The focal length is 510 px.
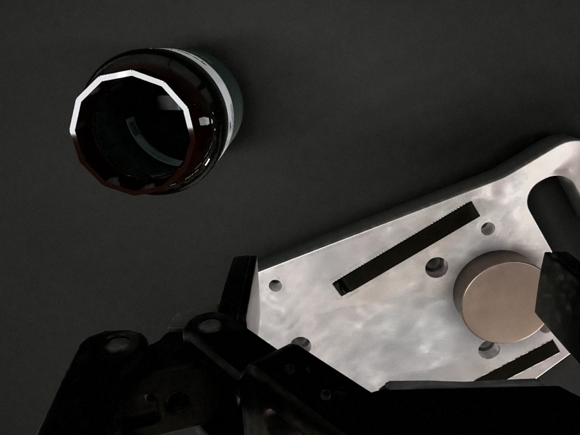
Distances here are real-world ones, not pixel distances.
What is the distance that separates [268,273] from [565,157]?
186 millimetres

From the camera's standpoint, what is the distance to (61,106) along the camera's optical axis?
0.304 metres

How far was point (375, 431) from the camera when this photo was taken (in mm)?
74

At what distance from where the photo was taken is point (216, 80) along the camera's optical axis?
230mm

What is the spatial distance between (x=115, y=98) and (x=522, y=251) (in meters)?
0.250

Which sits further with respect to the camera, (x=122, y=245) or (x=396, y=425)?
(x=122, y=245)

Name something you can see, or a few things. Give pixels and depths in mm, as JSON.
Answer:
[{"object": "bottle", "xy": [165, 112], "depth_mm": 303}]

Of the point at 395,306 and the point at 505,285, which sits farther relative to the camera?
the point at 395,306

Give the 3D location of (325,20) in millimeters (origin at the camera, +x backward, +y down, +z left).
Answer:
(-287, -112, -20)

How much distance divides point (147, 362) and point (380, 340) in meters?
0.246

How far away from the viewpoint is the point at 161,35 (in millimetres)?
291

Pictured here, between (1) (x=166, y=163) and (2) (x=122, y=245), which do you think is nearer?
(1) (x=166, y=163)

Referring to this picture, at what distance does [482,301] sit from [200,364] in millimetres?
234

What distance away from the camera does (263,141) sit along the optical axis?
0.310 meters

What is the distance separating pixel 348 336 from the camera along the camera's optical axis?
1.076 ft

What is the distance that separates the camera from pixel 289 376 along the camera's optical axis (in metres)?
0.086

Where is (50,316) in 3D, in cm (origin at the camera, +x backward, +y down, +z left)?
(-35.0, 6.9, 16.5)

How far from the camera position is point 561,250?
32.9 centimetres
